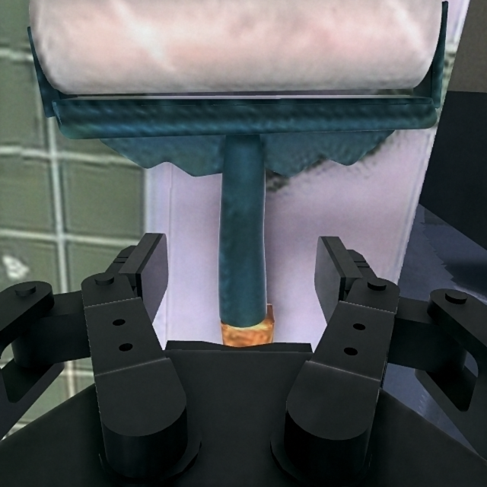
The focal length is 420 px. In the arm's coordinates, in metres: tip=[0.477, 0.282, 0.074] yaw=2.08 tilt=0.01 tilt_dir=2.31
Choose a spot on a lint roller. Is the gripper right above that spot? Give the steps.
Lint roller: at (298, 44)
Spot straight below the gripper: (241, 218)
Gap right in the picture ~ 0.022 m
Gap up in the picture ~ 0.076 m
Picture right, in the arm's axes = (cos(yaw), sin(yaw)) = (cos(2.08), sin(2.08)) = (-0.487, 0.873)
Picture up, in the arm's axes = (-sin(yaw), cos(yaw)) = (-0.873, -0.487)
Move = gap right * picture right + gap up * picture up = 0.022 * (-0.487, 0.873) + 0.076 * (-0.873, -0.487) = (-0.077, -0.018) m
Goal = tip + move = (0.477, 0.282) + (-0.077, -0.018) = (0.400, 0.264) m
Length of the move = sqrt((-0.077)**2 + (-0.018)**2) = 0.079 m
Lined up (within 0.02 m)? 0.079 >= 0.02, so no
